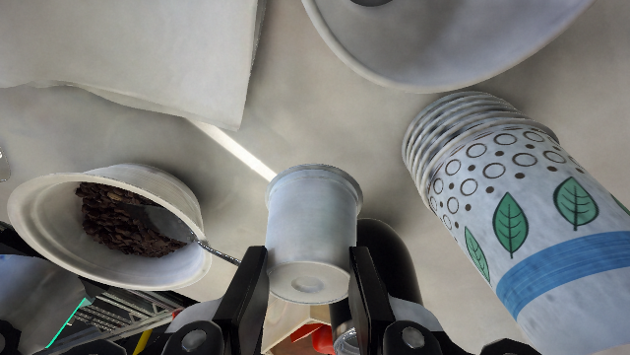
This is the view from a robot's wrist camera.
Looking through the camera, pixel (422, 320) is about 3 inches away.
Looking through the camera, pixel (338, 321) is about 8 inches away.
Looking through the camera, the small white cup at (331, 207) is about 4 inches away.
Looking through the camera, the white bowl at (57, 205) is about 9 inches away.
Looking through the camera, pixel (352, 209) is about 5 inches away.
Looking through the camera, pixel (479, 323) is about 18 inches away.
